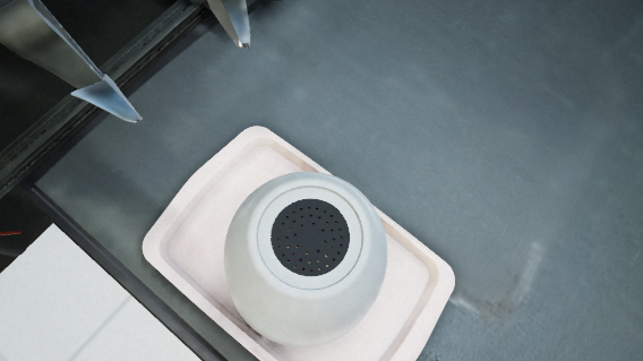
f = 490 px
viewer distance to the spot at pixel (x=358, y=70): 468 millimetres
the container at (x=282, y=301) camera depth: 289 millimetres
the spot at pixel (x=35, y=41)/the spot at pixel (x=438, y=190) farther from lens: The spot at pixel (x=438, y=190)
